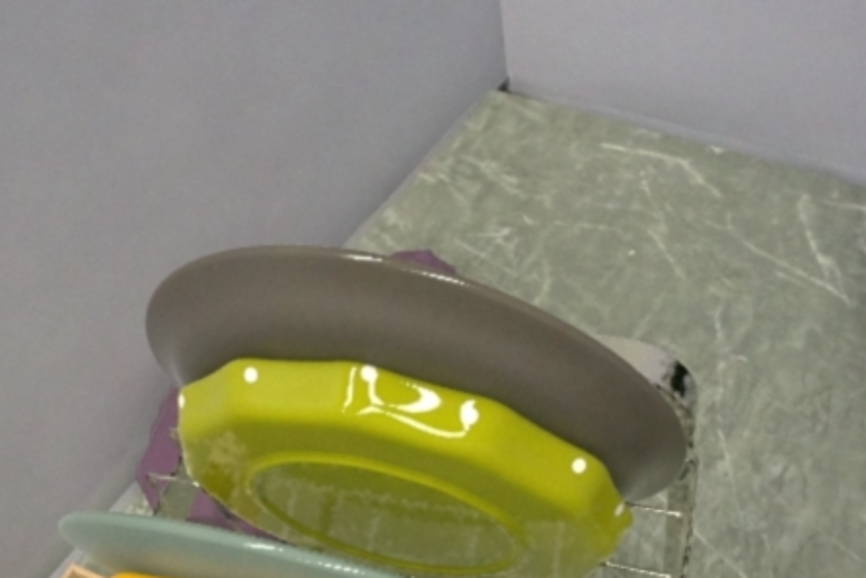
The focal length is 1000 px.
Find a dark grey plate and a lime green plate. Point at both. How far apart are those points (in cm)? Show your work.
Dark grey plate: at (565, 364), depth ≈ 33.2 cm
Lime green plate: at (403, 495), depth ≈ 39.1 cm
Difference across the image ≈ 7.1 cm
Depth difference = 39.1 − 33.2 = 5.9 cm
Distance = √(difference across the image² + depth difference²) = √(7.1² + 5.9²) = 9.2 cm
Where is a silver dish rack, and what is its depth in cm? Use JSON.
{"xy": [685, 390], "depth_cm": 43.7}
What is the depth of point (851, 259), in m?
0.96
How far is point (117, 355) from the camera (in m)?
0.91
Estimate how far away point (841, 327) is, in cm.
91.6
